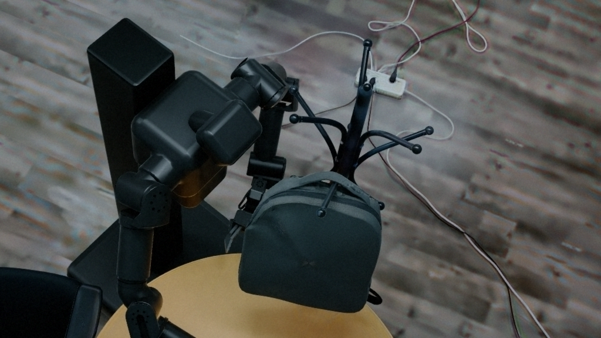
**What's the camera's distance to the black coat rack at (x=352, y=146)? Round it.**
2.0 m

**The spot at pixel (x=341, y=192) and the white power strip at (x=379, y=83): which one is nearer to the camera?**
the spot at pixel (x=341, y=192)

**Tell me the distance from the viewpoint to the spot at pixel (x=137, y=301). Round it.**
2.2 m

**How far off is the spot at pixel (x=114, y=56) from whoever took this picture? Round it.**
2.2 m

